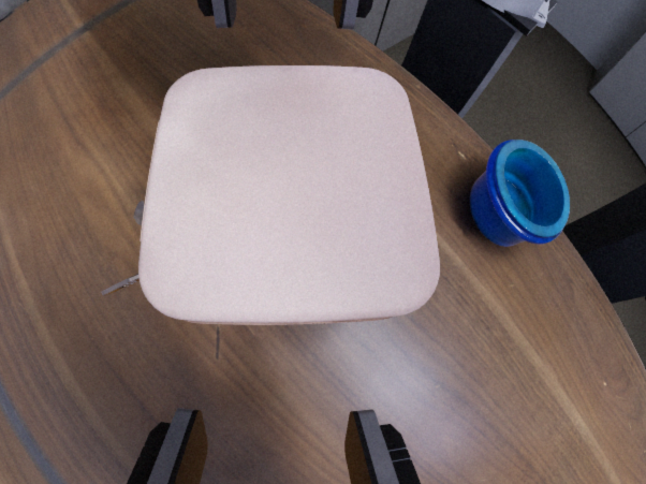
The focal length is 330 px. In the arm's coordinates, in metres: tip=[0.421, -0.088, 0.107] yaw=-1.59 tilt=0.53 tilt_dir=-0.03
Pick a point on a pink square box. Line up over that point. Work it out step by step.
Pink square box: pixel (238, 174)
Where the gripper would land: (278, 380)
Error right in the picture ≈ -0.013 m
Error up in the picture ≈ 0.085 m
Picture right, in the arm's axes = (cos(yaw), sin(yaw)) = (cos(-1.59), sin(-1.59)) = (-0.019, -1.000)
Picture up, in the arm's axes = (-sin(yaw), cos(yaw)) = (1.000, -0.019)
Move = error right × picture right + error up × picture up = -0.013 × (-0.019, -1.000) + 0.085 × (1.000, -0.019) = (0.085, 0.011) m
Target = tip + move = (0.421, -0.088) + (0.085, 0.011) = (0.506, -0.077) m
Distance to move = √(0.085² + 0.011²) = 0.086 m
Lined up before moving (within 0.02 m)? 0.086 ≥ 0.02, so no
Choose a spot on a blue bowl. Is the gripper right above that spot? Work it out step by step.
Blue bowl: pixel (527, 172)
Where the gripper would land: (278, 380)
Error right in the picture ≈ 0.202 m
Error up in the picture ≈ 0.142 m
Picture right, in the arm's axes = (cos(yaw), sin(yaw)) = (cos(-1.59), sin(-1.59)) = (-0.019, -1.000)
Picture up, in the arm's axes = (-sin(yaw), cos(yaw)) = (1.000, -0.019)
Move = error right × picture right + error up × picture up = 0.202 × (-0.019, -1.000) + 0.142 × (1.000, -0.019) = (0.138, -0.205) m
Target = tip + move = (0.421, -0.088) + (0.138, -0.205) = (0.559, -0.293) m
Distance to move = √(0.138² + (-0.205)²) = 0.247 m
Lined up (within 0.02 m)? 0.247 ≥ 0.02, so no
